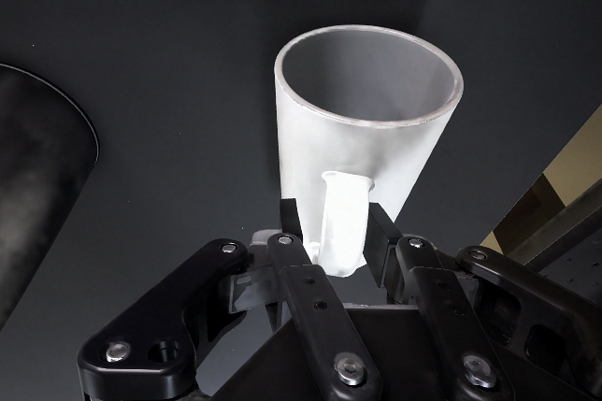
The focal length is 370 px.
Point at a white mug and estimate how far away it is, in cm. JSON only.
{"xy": [341, 147], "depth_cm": 15.3}
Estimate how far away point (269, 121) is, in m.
0.241
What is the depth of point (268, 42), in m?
0.204
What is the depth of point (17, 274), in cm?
17.7
